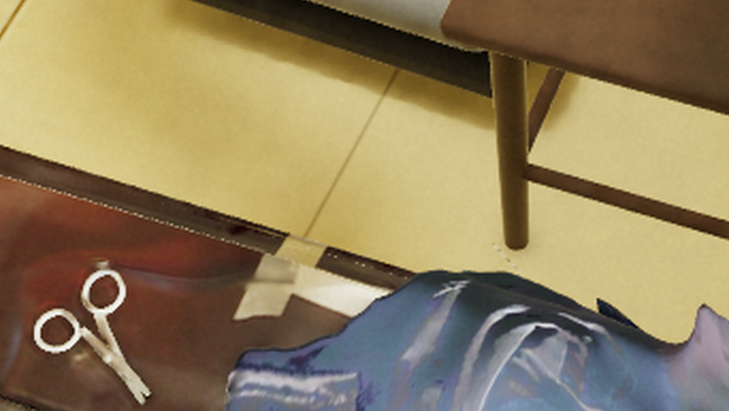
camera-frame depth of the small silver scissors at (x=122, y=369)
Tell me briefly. About 928 millimetres.
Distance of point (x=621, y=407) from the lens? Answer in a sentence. Its depth is about 846 millimetres.
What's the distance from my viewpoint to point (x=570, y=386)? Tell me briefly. About 844 millimetres from the camera.
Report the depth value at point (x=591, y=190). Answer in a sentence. It's 1612 millimetres away.
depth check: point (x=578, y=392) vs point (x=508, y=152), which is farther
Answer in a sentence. That's point (x=508, y=152).
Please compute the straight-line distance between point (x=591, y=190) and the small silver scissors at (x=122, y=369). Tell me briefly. Somewhere around 778 millimetres.
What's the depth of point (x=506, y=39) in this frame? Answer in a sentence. It's roughly 1391 millimetres from the lens.
